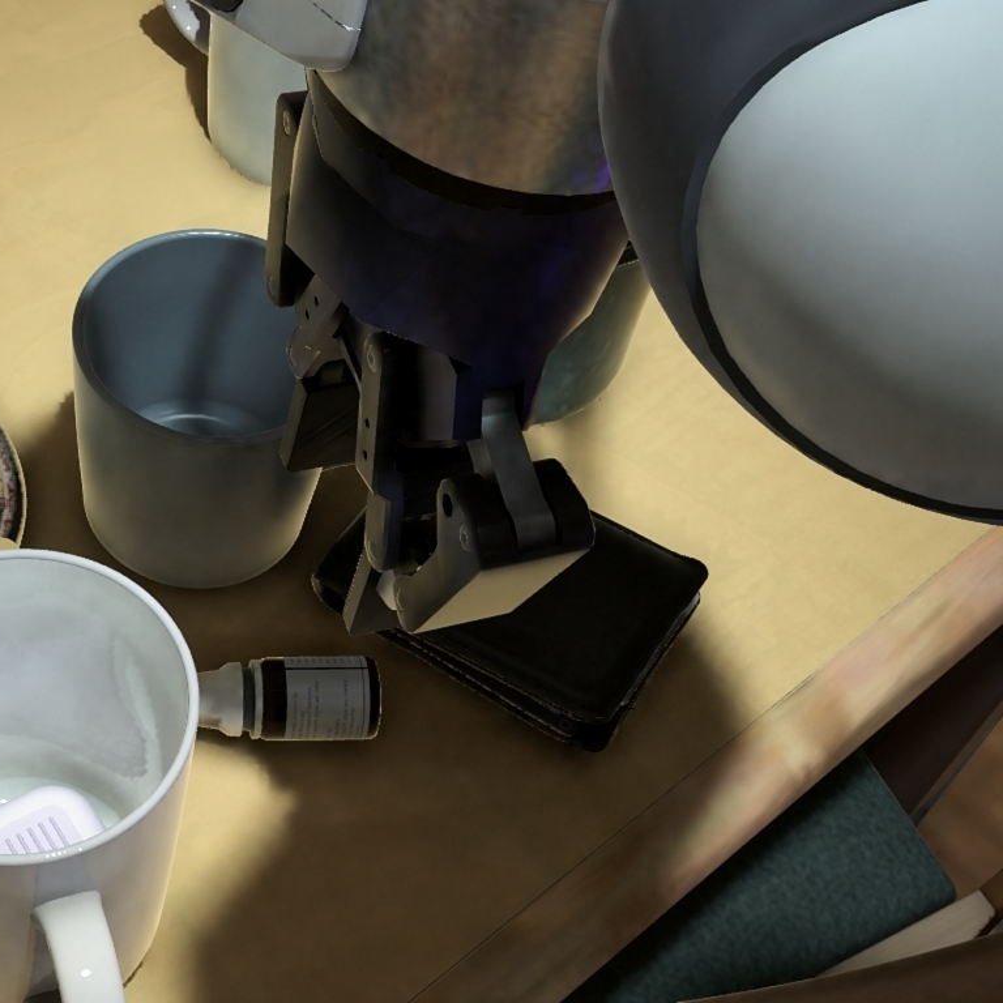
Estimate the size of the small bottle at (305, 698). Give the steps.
Physical size ≈ 3.7 cm
Endpoints: (262, 698), (381, 698)
Size in the image = 381 - 262 = 119 px
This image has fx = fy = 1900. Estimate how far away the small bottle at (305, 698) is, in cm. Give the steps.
Distance from the camera = focal length × physical size / size in the image = 1900 × 3.7 / 119 = 59.1 cm
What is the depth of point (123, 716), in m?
0.534
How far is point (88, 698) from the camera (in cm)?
53.9
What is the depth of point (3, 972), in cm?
49.5
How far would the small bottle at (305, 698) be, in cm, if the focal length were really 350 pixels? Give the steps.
Distance from the camera = focal length × physical size / size in the image = 350 × 3.7 / 119 = 10.9 cm
